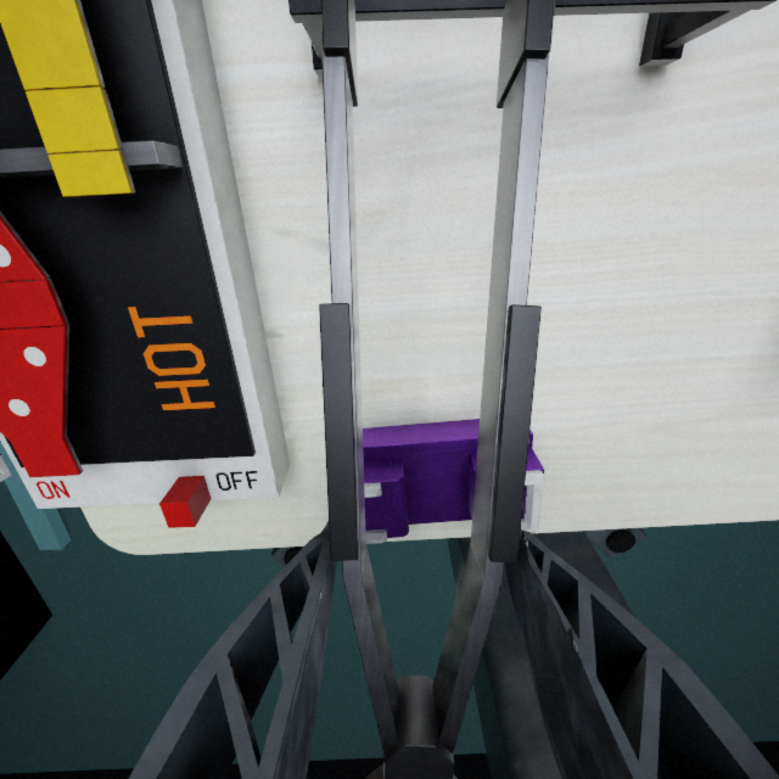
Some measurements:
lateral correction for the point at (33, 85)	left
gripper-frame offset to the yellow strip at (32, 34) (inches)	3.8 to the left / 3.7 up / 2.5 forward
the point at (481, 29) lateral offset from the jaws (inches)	1.0 to the right
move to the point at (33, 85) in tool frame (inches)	3.9 to the left / 3.3 up / 2.4 forward
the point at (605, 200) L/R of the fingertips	right
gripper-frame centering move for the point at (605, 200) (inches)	3.1 to the right / 2.1 up
